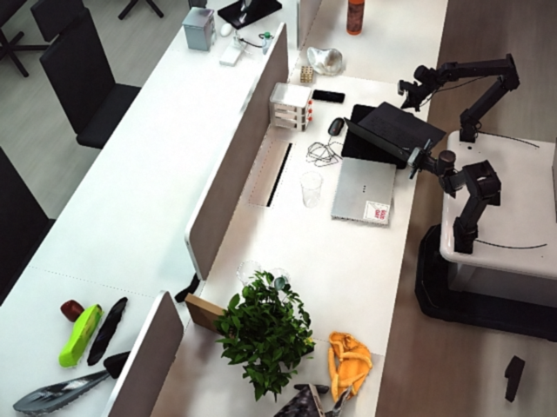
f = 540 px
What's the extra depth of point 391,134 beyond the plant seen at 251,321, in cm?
70 centimeters, approximately.
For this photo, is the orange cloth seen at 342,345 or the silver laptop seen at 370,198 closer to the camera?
It's the orange cloth.
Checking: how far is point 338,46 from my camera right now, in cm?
Point 338,46 sits about 285 centimeters away.
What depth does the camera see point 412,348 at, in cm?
I'd estimate 261 centimeters.
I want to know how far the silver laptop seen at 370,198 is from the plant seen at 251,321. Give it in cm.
roughly 79 centimeters
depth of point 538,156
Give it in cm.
Roughly 233 centimeters from the viewpoint.
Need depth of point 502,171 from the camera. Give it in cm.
Close to 229 centimeters.
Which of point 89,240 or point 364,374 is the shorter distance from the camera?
Should be point 364,374.
